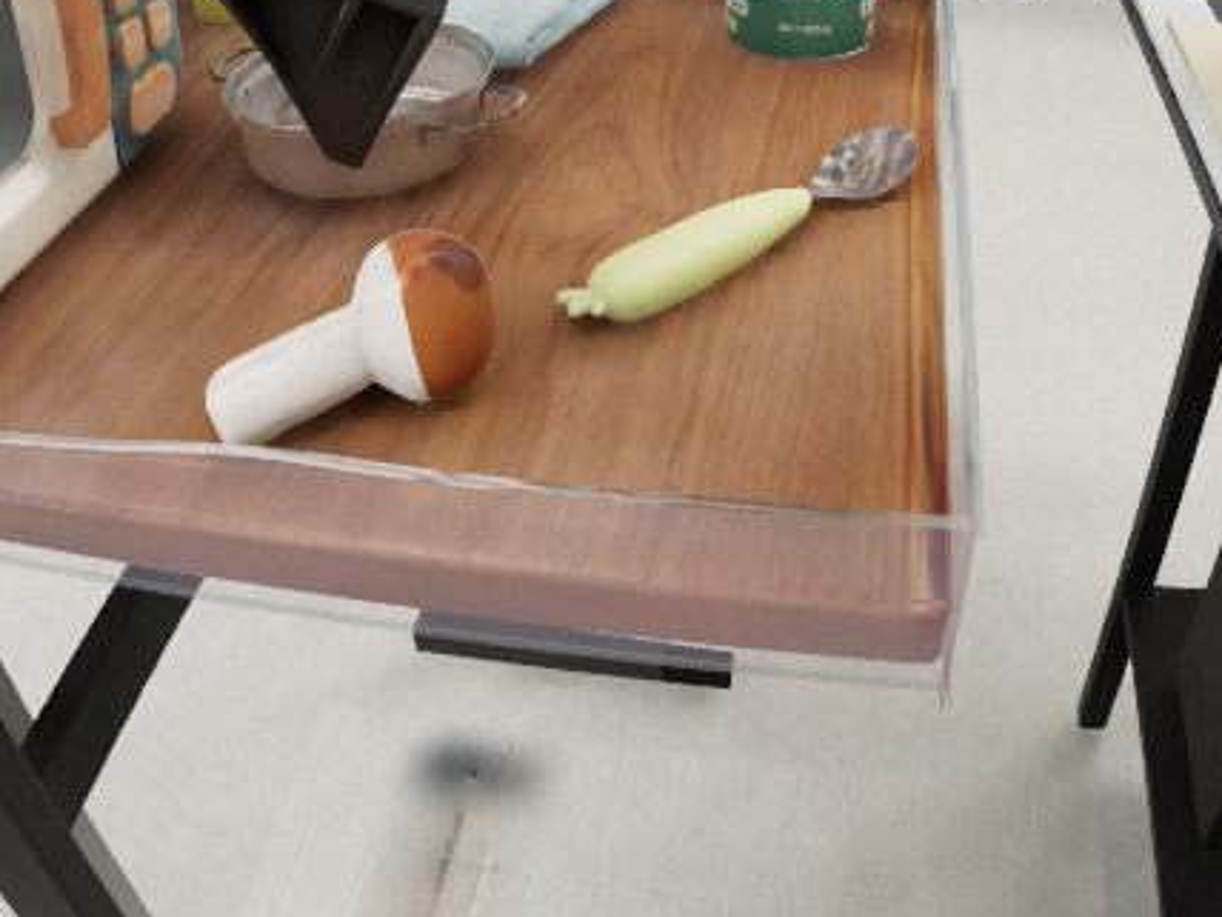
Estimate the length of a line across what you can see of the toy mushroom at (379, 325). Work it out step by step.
True size ≈ 7.2 cm
Endpoints: (225, 364), (496, 297)
Apparent size = sqrt((496 - 225)^2 + (364 - 297)^2) = 279 px
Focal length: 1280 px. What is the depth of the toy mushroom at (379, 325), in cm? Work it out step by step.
Depth = focal length * true size / apparent size = 1280 * 7.2 / 279 = 33.0 cm
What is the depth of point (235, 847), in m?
0.942
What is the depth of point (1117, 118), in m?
2.125
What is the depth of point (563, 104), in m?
0.489
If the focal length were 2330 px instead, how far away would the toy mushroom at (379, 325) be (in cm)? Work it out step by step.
Depth = focal length * true size / apparent size = 2330 * 7.2 / 279 = 60.1 cm
